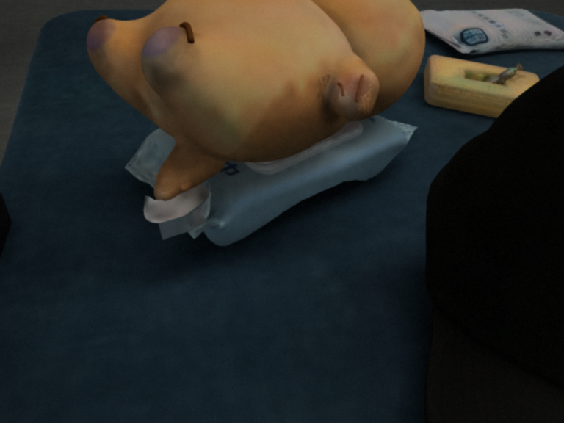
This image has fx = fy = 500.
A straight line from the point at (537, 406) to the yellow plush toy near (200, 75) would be 0.19 metres long.
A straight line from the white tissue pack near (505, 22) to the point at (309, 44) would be 0.48 metres long.
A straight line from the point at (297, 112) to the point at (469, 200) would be 0.09 metres long.
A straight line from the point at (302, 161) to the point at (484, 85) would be 0.26 metres long.
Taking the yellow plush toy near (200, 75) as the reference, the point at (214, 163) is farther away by 0.05 metres.
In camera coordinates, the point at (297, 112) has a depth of 0.25 metres.
